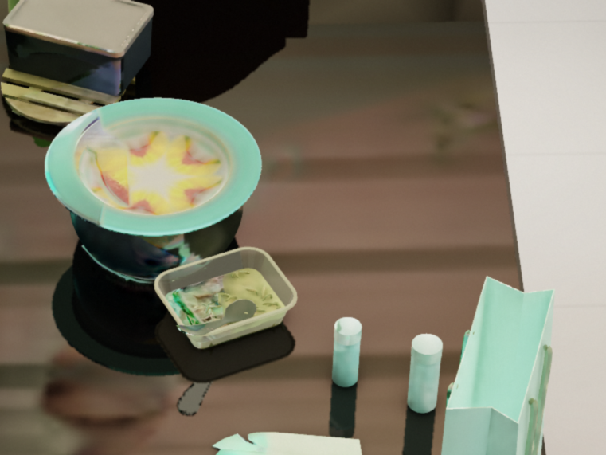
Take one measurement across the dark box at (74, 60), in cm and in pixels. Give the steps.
True size ~ 18.3 cm
Edges: (9, 66), (150, 55)
Size in the image = sqrt((150 - 9)**2 + (66 - 55)**2) = 141 px
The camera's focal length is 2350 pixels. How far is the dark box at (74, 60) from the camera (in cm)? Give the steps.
Distance = focal length * true size / size in the image = 2350 * 18.3 / 141 = 305.0 cm
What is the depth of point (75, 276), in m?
2.77
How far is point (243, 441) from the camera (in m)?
2.56
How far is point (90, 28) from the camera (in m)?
2.99
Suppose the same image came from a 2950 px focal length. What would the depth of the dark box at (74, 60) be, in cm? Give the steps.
Distance = focal length * true size / size in the image = 2950 * 18.3 / 141 = 382.9 cm
